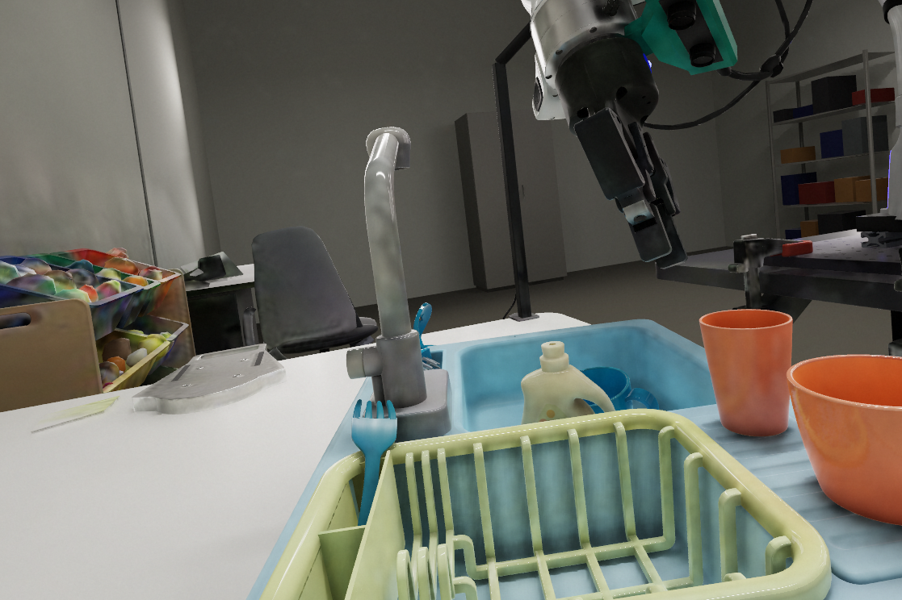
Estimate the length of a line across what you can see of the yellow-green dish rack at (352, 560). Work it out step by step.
True size ≈ 18.7 cm
Edge pixels: (300, 519), (804, 519)
Size in the image = 804 - 300 = 504 px
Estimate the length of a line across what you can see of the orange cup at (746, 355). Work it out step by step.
True size ≈ 6.4 cm
Edge pixels: (746, 308), (746, 435)
Size in the image = 435 - 308 = 127 px
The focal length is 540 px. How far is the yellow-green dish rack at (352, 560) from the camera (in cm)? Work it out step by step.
Distance from the camera = focal length × true size / size in the image = 540 × 18.7 / 504 = 20.0 cm
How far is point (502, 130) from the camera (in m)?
0.985
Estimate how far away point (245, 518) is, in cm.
42.7
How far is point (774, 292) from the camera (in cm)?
61.2
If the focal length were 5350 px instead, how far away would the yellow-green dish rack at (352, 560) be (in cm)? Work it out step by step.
Distance from the camera = focal length × true size / size in the image = 5350 × 18.7 / 504 = 198.5 cm
